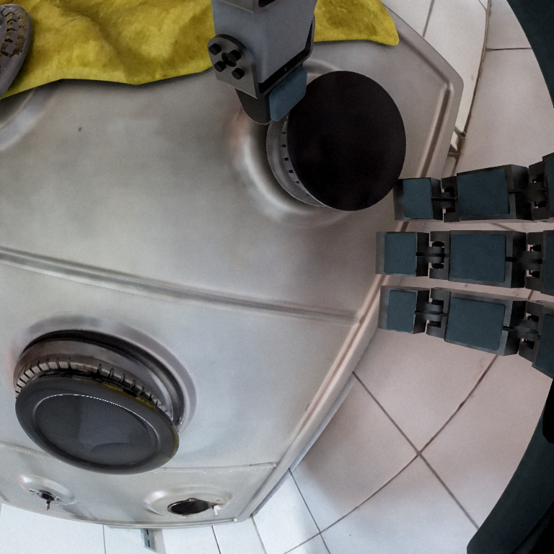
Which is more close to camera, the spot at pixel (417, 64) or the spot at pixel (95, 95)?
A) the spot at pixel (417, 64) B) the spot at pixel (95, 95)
B
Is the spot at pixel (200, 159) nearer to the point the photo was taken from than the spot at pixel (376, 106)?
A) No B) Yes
A
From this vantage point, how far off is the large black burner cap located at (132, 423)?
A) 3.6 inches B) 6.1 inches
B
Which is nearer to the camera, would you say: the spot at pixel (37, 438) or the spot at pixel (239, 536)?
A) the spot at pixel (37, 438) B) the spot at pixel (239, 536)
A
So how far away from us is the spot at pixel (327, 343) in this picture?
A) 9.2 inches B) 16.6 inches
A
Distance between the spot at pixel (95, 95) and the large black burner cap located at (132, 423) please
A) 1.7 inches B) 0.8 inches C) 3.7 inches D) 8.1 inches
D
